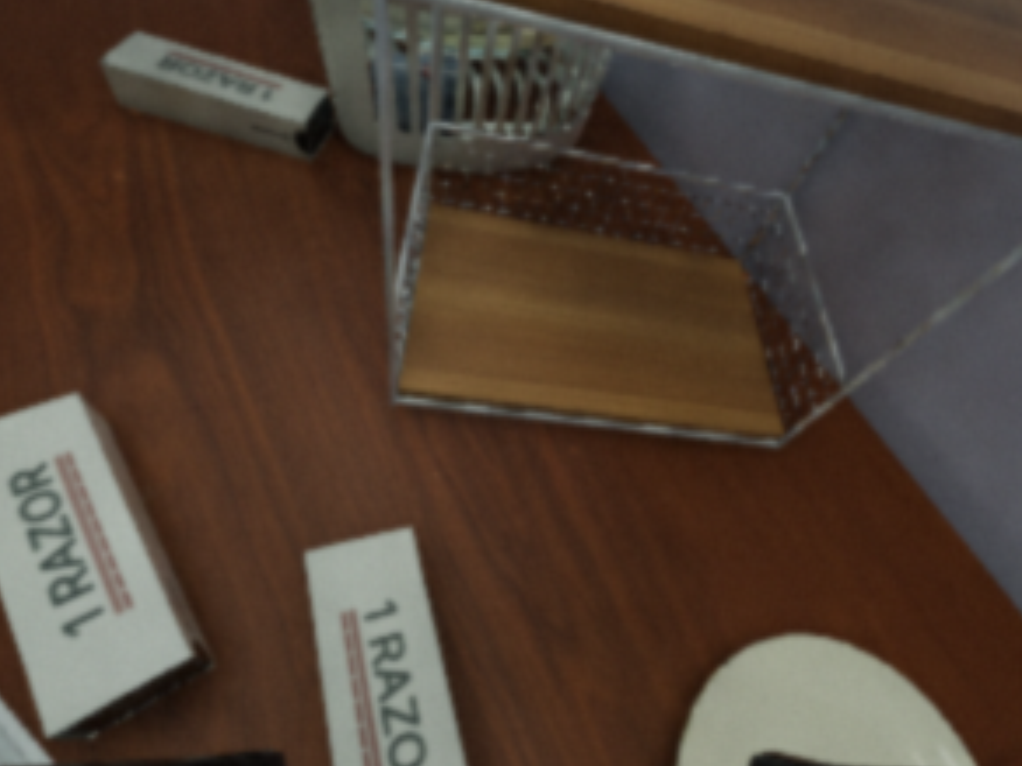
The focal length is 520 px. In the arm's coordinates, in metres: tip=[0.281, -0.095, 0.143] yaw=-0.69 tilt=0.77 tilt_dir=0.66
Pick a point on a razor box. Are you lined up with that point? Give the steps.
Razor box: at (33, 484)
Going straight down, the gripper lands at: (451, 736)
Gap right in the image ≈ -0.215 m
Gap up in the image ≈ 0.110 m
Image right, in the arm's axes = (cos(yaw), sin(yaw)) = (cos(-0.69), sin(-0.69)) = (0.771, -0.637)
Image up, in the arm's axes = (-sin(yaw), cos(yaw)) = (0.637, 0.771)
Move = gap right × image right + gap up × image up = -0.215 × (0.771, -0.637) + 0.110 × (0.637, 0.771) = (-0.096, 0.222) m
Goal = tip + move = (0.281, -0.095) + (-0.096, 0.222) = (0.185, 0.127) m
Distance to move = √((-0.096)² + 0.222²) = 0.242 m
Lined up (within 0.02 m)? 0.242 ≥ 0.02, so no
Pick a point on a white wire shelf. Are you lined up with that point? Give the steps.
White wire shelf: at (460, 5)
Going straight down, the gripper lands at: (451, 736)
Gap right in the image ≈ -0.026 m
Gap up in the image ≈ 0.204 m
Image right, in the arm's axes = (cos(yaw), sin(yaw)) = (cos(-0.69), sin(-0.69)) = (0.771, -0.637)
Image up, in the arm's axes = (-sin(yaw), cos(yaw)) = (0.637, 0.771)
Move = gap right × image right + gap up × image up = -0.026 × (0.771, -0.637) + 0.204 × (0.637, 0.771) = (0.110, 0.174) m
Goal = tip + move = (0.281, -0.095) + (0.110, 0.174) = (0.391, 0.079) m
Distance to move = √(0.110² + 0.174²) = 0.206 m
Lined up (within 0.02 m)? 0.206 ≥ 0.02, so no
